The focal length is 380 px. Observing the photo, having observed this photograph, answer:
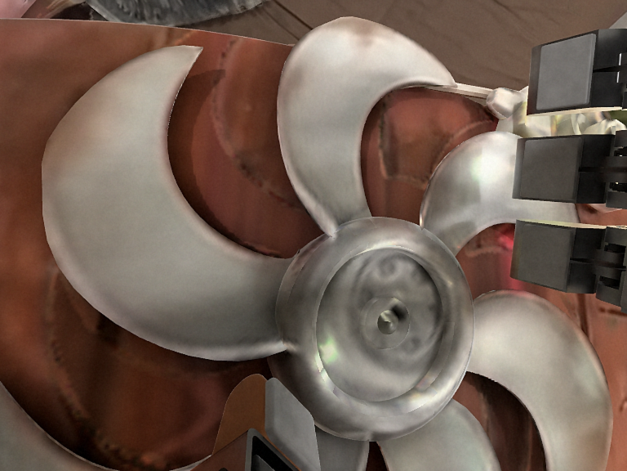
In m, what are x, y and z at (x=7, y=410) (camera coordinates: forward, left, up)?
(0.119, 0.095, -0.054)

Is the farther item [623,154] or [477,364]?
[477,364]

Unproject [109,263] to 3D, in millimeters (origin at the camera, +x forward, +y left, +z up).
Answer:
(130, 69, -10)

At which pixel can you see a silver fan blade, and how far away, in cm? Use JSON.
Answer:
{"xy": [375, 375], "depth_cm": 16.0}

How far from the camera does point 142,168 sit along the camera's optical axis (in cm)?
14.7

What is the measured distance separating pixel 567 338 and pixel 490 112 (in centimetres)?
13.8

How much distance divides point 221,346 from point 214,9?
0.681 m

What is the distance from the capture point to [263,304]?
15.2 cm

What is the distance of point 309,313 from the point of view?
0.145m

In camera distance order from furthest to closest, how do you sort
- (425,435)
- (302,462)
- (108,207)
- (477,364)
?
(477,364) > (425,435) > (108,207) > (302,462)

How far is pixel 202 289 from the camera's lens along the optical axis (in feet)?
0.473

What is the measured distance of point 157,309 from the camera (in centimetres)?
13.2

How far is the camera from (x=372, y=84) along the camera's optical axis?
197 millimetres

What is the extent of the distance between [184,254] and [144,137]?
0.160 feet

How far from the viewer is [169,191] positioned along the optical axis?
150 millimetres

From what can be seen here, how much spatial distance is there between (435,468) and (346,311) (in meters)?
0.081

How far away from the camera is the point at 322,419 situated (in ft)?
0.469

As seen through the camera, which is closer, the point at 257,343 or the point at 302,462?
the point at 302,462
